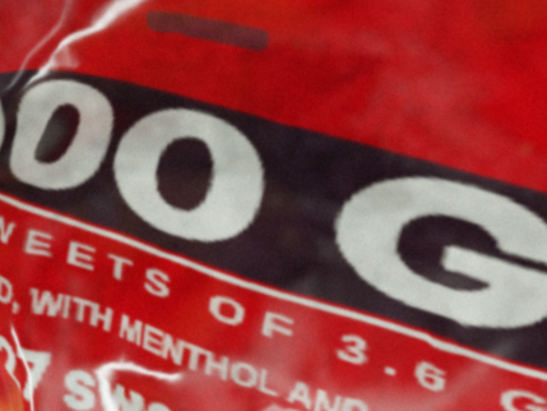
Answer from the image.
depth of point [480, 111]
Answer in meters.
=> 0.075 m.
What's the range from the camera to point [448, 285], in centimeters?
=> 7.8 cm.
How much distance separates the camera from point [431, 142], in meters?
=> 0.077 m.
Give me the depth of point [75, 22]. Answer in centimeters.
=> 9.0 cm.
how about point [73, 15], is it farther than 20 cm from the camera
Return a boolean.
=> False
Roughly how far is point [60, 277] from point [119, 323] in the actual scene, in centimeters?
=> 0.8 cm.
